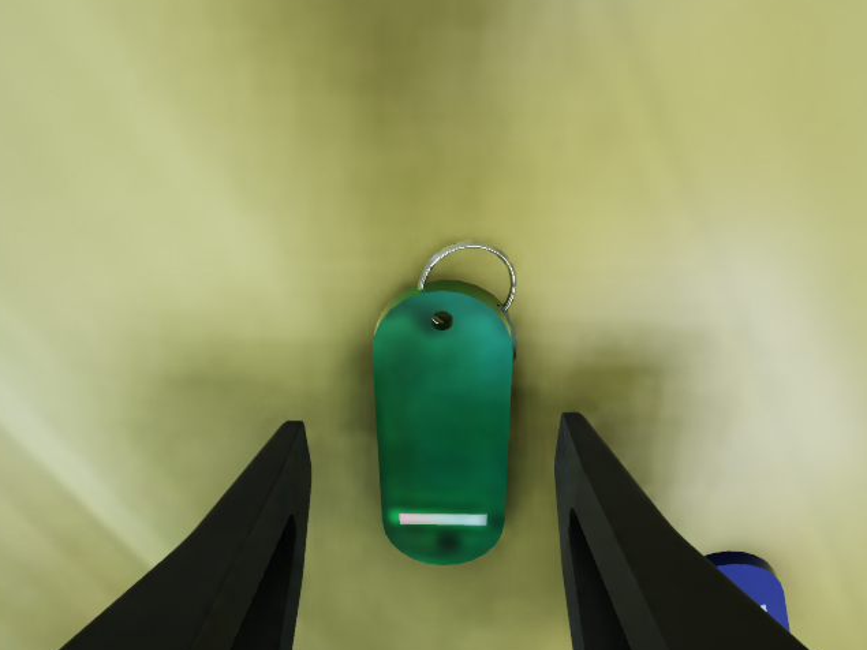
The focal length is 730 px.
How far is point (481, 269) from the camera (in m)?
0.12
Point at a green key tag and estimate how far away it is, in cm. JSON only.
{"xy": [462, 424], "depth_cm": 12.3}
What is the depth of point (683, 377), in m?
0.12
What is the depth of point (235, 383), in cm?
12.7
